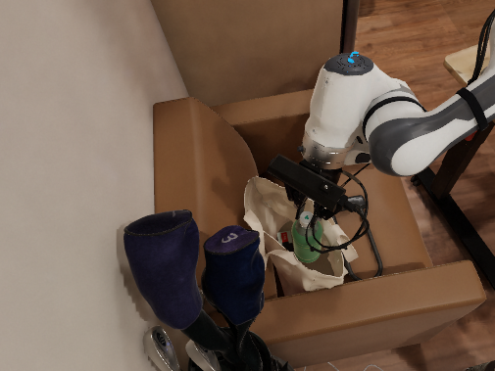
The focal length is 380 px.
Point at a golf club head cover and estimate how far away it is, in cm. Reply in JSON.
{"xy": [245, 269], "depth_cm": 60.7}
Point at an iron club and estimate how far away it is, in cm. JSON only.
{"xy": [161, 342], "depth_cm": 69.8}
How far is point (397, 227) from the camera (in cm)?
124.1
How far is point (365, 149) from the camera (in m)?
0.664
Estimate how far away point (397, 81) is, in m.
0.598
